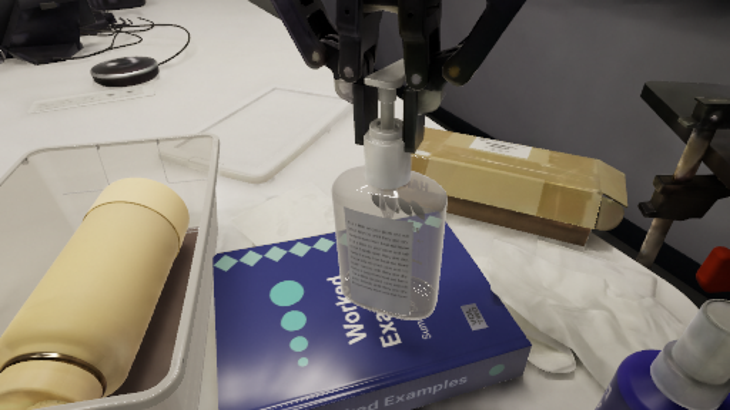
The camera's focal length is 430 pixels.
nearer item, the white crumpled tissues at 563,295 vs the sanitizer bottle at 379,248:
sanitizer bottle
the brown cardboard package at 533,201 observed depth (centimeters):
49.6
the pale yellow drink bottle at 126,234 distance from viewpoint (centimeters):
38.5
